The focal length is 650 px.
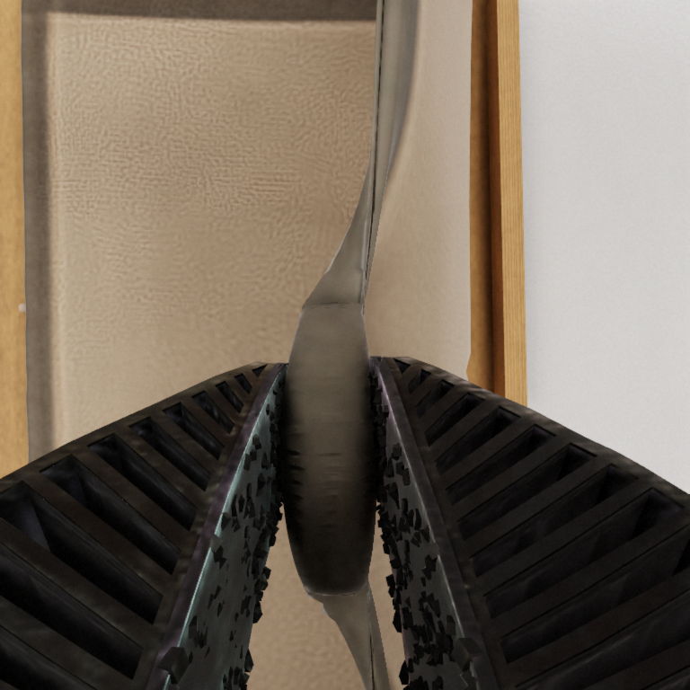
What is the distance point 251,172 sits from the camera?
0.816 ft

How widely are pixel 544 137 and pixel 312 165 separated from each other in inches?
3.77

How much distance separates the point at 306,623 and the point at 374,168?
0.678 feet

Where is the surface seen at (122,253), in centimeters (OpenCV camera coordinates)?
(-8.5, -3.5, 24.9)

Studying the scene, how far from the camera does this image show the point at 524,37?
0.866ft

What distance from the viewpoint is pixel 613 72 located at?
264 millimetres

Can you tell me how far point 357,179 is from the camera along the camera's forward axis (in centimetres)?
24.9

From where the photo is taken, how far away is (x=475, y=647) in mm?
38

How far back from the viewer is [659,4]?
0.264 meters

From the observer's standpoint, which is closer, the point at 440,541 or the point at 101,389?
the point at 440,541

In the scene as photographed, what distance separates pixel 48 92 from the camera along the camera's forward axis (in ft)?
0.821

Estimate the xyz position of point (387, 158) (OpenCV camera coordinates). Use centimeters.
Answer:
(0.6, -2.4, 8.5)

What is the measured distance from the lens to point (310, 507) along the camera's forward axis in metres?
0.066

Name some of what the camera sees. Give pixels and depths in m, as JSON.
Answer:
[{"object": "wooden tray wall", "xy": [509, 152], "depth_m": 0.238}]

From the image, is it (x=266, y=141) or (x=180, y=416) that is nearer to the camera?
(x=180, y=416)

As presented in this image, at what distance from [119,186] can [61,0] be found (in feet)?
0.247

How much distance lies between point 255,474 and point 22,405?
0.224 metres
